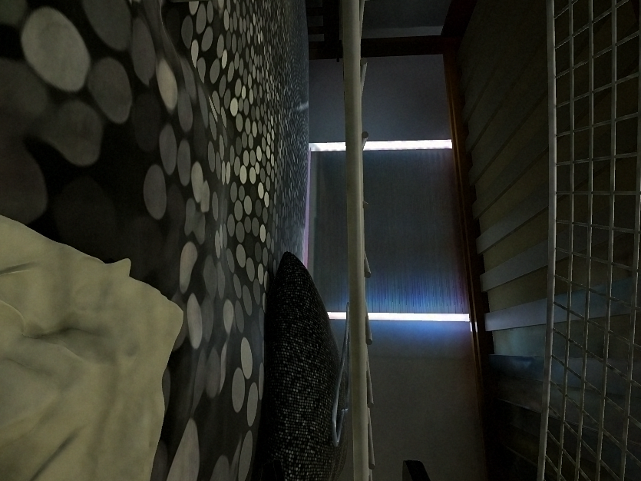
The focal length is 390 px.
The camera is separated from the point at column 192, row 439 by 35.8cm.
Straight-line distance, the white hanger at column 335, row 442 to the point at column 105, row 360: 54.0cm.
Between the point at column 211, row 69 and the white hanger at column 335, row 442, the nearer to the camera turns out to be the point at column 211, row 69.
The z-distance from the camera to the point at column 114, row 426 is 20.1cm.
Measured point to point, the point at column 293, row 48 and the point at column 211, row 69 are 66.3cm apart.
